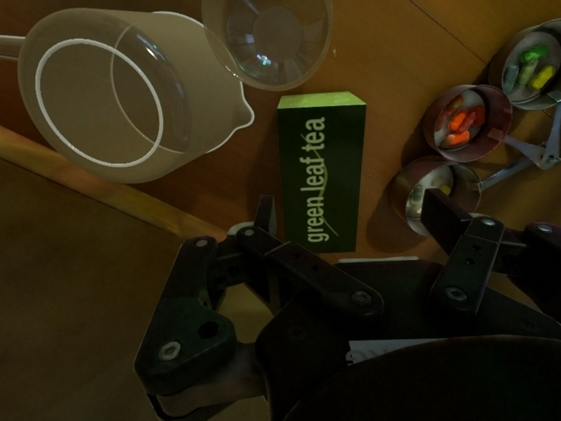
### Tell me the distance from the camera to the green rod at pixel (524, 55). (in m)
0.24

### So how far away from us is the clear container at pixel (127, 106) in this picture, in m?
0.18

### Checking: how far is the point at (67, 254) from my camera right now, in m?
0.24

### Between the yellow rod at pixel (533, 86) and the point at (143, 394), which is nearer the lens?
point at (143, 394)

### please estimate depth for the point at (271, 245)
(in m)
0.11

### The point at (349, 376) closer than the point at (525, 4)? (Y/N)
Y

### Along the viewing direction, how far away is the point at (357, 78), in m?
0.27

